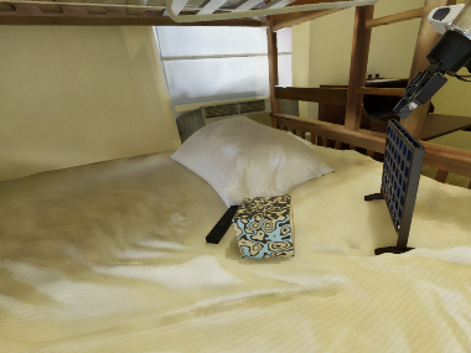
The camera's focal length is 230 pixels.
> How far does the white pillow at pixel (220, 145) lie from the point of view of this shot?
I'd say 86.9 centimeters.
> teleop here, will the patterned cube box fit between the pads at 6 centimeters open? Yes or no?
No.
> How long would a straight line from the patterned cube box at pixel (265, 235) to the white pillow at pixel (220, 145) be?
approx 49.0 centimeters
